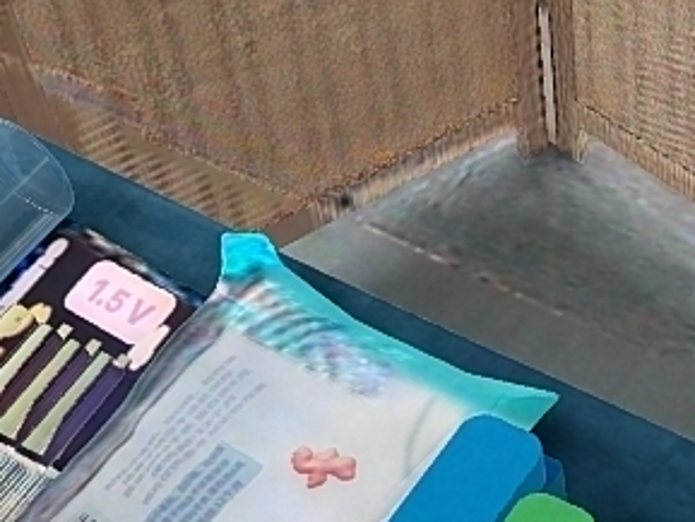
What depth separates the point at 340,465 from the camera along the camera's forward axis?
61.6 cm

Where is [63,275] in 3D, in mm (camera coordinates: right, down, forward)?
(-114, 6, 758)

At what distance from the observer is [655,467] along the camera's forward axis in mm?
661

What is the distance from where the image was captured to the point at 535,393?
65.3cm

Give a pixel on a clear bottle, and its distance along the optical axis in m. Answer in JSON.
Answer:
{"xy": [6, 193], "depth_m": 0.743}

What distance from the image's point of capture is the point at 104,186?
0.801 m

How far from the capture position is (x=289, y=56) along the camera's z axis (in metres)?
1.580

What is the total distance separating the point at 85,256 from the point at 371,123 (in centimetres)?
93.0

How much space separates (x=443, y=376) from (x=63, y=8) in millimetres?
855

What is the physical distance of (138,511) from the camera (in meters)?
0.610

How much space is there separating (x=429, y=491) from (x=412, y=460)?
47 mm

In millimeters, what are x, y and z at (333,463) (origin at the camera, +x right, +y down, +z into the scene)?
(-5, 66, 616)

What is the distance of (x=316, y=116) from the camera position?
1639 millimetres

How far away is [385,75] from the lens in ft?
5.411

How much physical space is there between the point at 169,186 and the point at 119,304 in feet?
2.846
